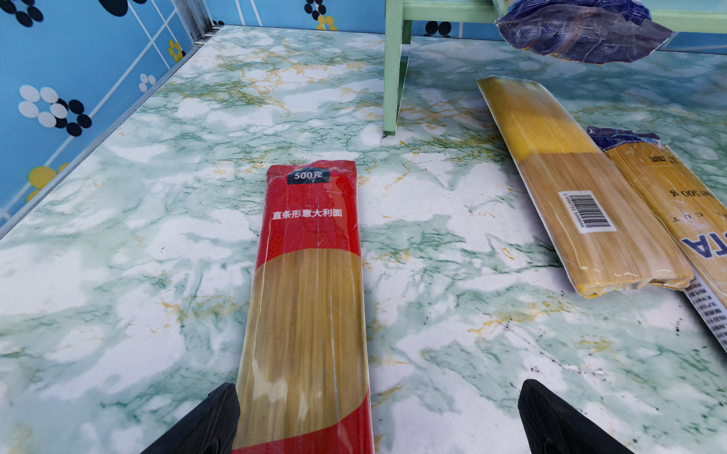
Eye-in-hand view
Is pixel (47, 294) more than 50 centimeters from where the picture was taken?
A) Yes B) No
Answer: B
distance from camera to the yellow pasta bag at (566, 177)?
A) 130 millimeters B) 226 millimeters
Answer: B
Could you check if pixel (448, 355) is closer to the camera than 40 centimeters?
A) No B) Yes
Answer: B
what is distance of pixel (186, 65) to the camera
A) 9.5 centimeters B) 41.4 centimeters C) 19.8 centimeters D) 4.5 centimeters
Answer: B
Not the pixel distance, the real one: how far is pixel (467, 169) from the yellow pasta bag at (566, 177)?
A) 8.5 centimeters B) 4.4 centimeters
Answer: A
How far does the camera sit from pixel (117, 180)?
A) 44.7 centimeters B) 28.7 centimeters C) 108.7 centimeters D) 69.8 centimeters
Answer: B
